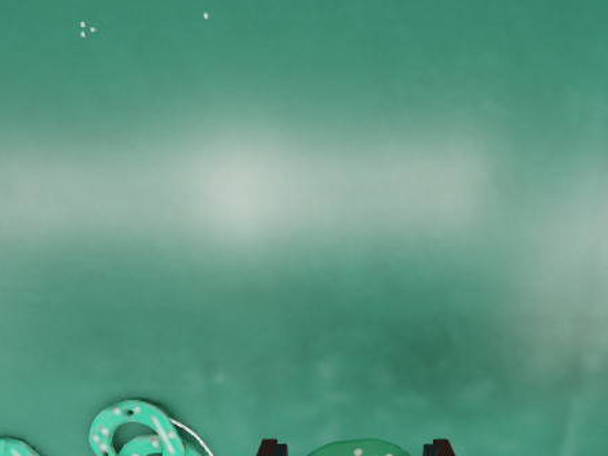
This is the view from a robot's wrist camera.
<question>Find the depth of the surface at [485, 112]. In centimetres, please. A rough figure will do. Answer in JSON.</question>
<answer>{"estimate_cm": 17}</answer>
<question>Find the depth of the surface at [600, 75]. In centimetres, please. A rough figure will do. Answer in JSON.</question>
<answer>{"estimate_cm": 16}</answer>
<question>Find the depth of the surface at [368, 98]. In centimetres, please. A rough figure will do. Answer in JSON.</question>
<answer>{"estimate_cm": 17}</answer>
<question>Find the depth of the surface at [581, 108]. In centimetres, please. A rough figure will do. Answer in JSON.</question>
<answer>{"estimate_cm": 16}</answer>
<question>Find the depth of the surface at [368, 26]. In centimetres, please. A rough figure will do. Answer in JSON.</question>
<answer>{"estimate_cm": 17}</answer>
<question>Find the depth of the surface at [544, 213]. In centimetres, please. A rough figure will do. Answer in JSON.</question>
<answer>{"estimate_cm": 17}</answer>
